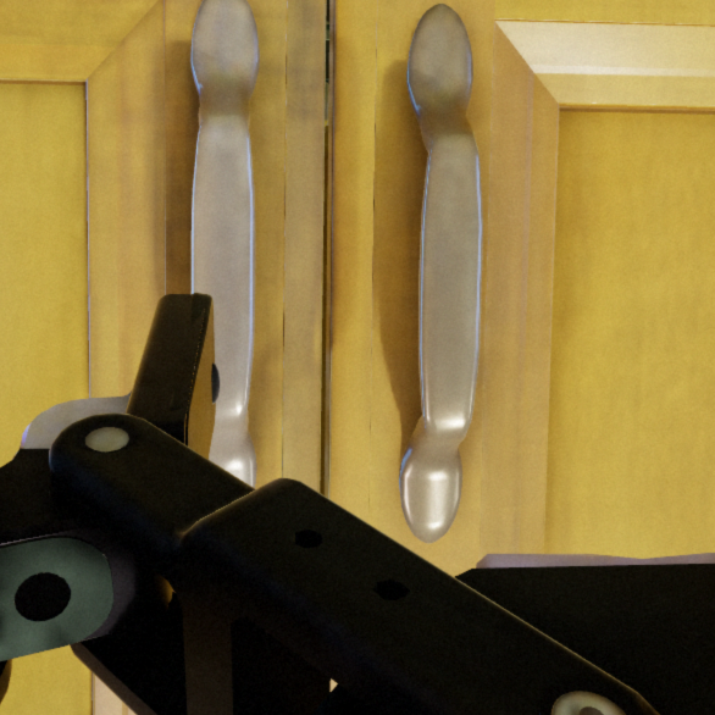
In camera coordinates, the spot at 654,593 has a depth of 9.4 cm.
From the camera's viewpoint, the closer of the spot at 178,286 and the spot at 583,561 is the spot at 583,561.
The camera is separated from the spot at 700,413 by 28.1 cm.
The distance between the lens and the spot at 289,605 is 8.2 cm.
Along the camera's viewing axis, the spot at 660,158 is 27.0 cm out.
